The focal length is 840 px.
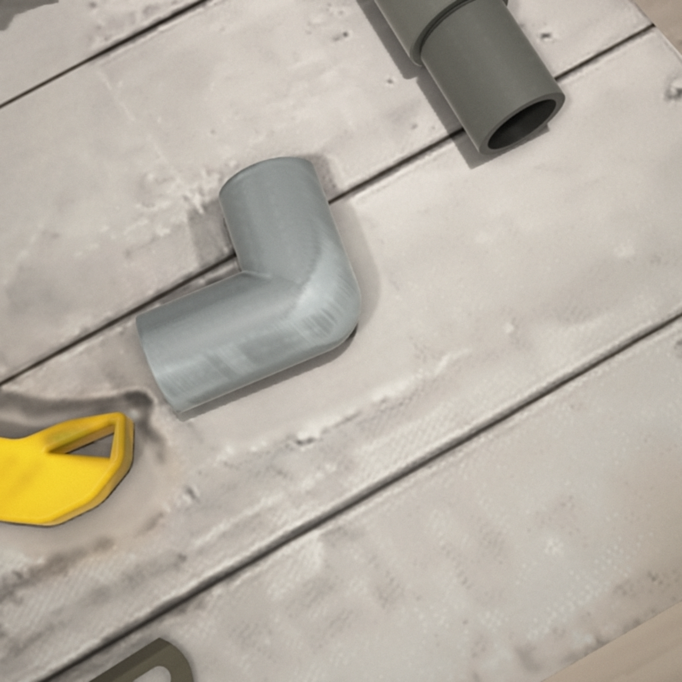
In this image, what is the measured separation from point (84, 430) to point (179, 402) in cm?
2.8

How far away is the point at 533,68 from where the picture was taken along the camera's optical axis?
235 millimetres

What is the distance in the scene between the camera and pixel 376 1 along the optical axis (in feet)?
0.84

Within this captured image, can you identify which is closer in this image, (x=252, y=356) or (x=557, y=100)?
(x=252, y=356)

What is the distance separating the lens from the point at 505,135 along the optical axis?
0.26 meters

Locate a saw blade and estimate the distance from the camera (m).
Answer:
(140,663), 0.220 m

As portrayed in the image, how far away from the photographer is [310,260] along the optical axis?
220mm

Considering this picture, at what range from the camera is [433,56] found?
0.24m

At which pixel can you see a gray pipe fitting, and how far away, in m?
(493, 79), 0.234 m

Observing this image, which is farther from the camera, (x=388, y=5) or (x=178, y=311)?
(x=388, y=5)

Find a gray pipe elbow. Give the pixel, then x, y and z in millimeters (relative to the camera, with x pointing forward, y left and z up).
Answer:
(318, 299), at (218, 6, 11)

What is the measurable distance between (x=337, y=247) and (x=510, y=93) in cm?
6.5

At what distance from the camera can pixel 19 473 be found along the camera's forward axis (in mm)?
222

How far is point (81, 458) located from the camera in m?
0.22

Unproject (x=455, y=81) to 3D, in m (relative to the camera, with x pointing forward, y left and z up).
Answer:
(0.241, -0.033, 0.074)

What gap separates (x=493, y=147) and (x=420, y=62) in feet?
0.12

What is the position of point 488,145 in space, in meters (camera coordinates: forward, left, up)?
(0.251, -0.044, 0.058)

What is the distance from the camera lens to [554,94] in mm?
235
